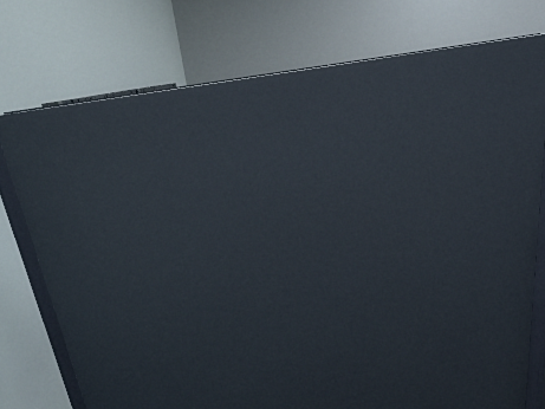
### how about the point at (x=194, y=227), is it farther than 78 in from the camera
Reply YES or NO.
NO

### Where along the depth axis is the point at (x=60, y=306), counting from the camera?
38.6 in

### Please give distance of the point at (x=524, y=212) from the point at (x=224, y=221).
22.3 in

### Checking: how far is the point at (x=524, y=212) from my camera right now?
36.3 in

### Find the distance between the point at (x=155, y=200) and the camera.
36.2 in

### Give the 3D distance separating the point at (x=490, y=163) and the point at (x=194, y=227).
22.0 in

